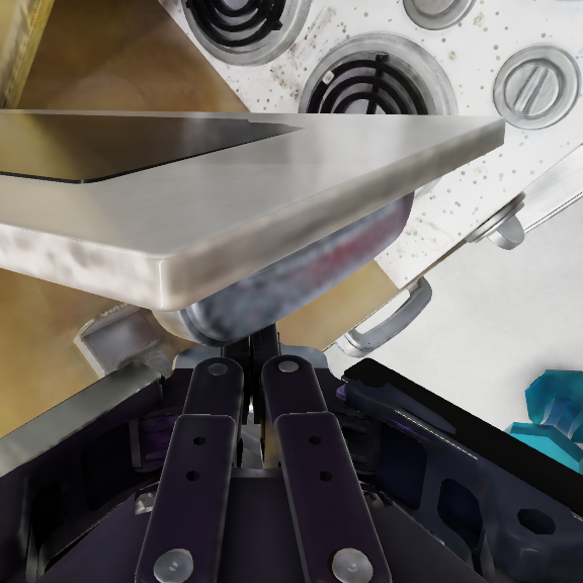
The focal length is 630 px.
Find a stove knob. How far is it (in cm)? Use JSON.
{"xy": [536, 86], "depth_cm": 39.7}
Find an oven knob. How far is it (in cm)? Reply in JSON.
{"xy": [511, 230], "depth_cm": 50.5}
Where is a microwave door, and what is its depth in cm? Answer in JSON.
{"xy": [90, 181], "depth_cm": 14.0}
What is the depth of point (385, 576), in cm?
9.0
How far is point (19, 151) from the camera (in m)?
0.188
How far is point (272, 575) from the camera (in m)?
0.097
